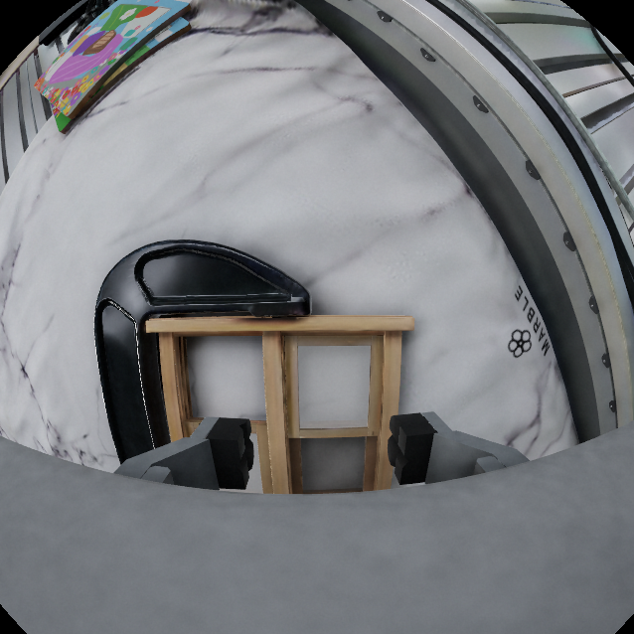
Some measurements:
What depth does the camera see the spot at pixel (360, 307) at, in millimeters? Seen from the camera, the spot at pixel (360, 307) lies at a depth of 158 mm.
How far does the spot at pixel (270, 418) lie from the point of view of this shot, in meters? The depth of the spot at pixel (270, 418) is 0.147 m.
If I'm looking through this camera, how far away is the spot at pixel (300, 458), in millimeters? The distance from the camera to the spot at pixel (300, 458) is 158 mm.
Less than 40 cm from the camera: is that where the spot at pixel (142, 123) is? yes
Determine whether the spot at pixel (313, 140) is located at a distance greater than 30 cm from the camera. no
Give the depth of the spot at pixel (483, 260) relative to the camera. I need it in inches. Measured from the camera, the spot at pixel (483, 260) is 5.9 in away.
